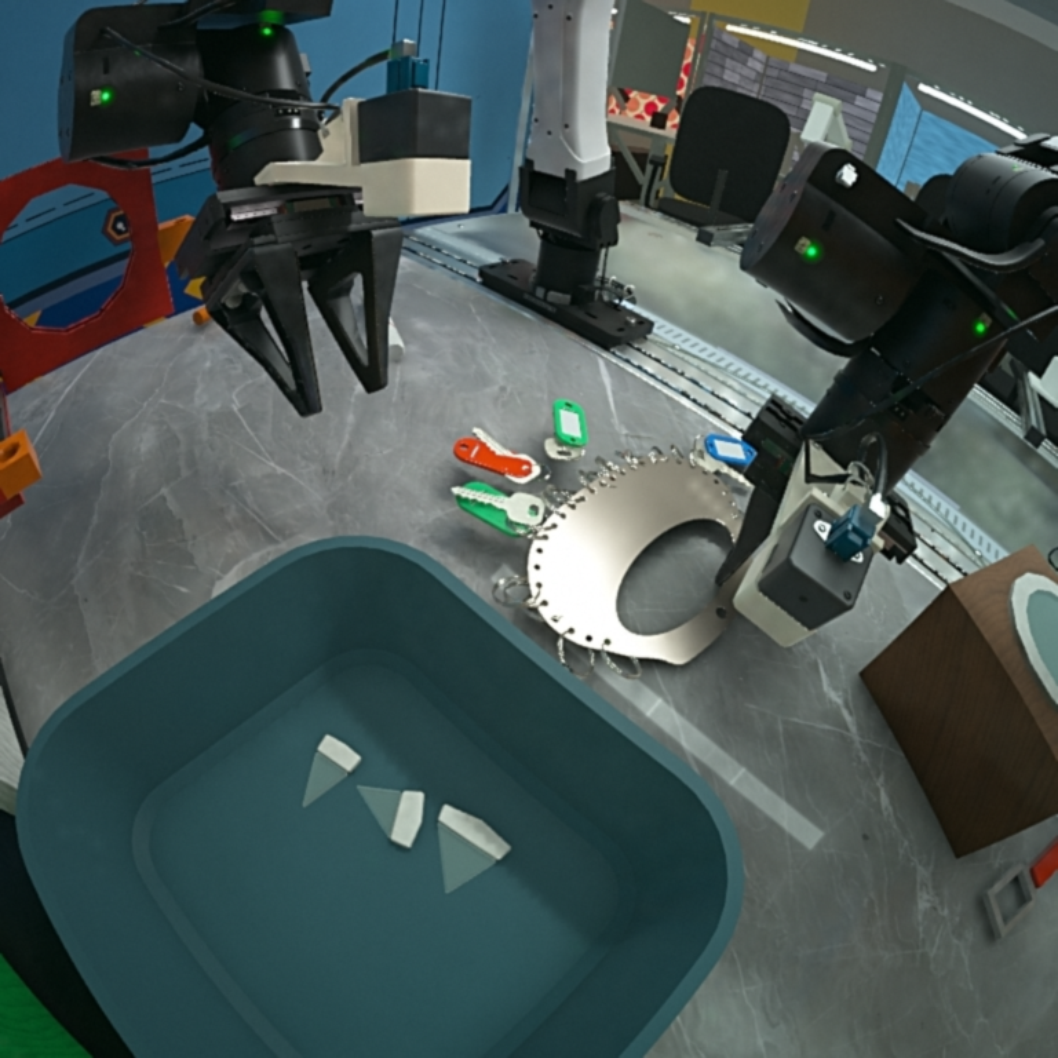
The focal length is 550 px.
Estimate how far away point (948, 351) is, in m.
0.177
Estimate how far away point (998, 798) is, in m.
0.180
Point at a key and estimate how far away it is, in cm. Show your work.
Position in the image: (493, 462)
Edges: (460, 439), (533, 480)
Apparent size = √((533 − 460)² + (480 − 439)²) = 84 px
Actual size ≈ 5.2 cm
Depth = focal length × actual size ÷ apparent size = 550 × 5.2 ÷ 84 = 34.0 cm
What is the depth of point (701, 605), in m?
0.304
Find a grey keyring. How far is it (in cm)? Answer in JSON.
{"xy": [579, 557], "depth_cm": 29.0}
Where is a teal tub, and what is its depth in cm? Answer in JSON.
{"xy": [211, 876], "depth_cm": 16.8}
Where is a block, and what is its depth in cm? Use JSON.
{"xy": [969, 690], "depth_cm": 20.5}
